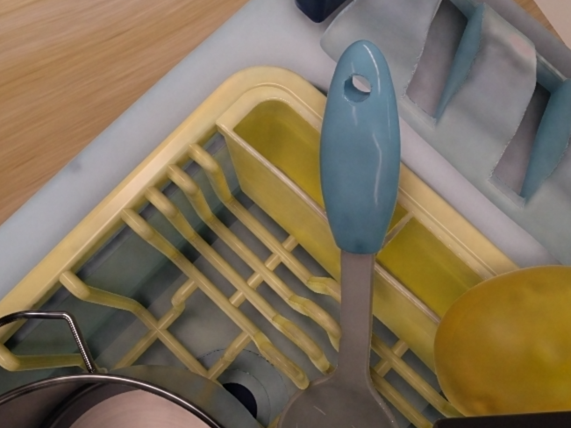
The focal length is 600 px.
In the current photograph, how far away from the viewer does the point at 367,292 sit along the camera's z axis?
0.163 meters

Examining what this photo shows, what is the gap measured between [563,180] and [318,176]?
2.75 inches

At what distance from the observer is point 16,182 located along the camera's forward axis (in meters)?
0.260

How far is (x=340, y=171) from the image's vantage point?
14.4 cm

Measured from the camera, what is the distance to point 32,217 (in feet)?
0.552

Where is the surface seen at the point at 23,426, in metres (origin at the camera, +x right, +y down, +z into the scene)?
(-0.082, 0.067, 0.185)

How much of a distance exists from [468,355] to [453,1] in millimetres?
106

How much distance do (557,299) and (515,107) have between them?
0.165 ft

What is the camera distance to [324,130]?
0.143 m

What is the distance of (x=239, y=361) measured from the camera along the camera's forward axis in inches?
8.81

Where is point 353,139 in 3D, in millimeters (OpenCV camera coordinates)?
(16, -17, 138)

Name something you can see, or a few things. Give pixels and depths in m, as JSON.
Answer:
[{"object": "spoon", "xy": [365, 174], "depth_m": 0.142}, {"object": "yellow dish rack", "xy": [281, 153], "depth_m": 0.198}]

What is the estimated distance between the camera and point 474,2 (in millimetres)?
174

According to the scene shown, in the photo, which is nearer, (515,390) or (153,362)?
(515,390)

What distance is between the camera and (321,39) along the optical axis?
7.02 inches

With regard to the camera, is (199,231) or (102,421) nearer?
(102,421)

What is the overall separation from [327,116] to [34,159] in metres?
0.171

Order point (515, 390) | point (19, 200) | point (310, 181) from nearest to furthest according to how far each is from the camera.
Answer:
1. point (515, 390)
2. point (310, 181)
3. point (19, 200)
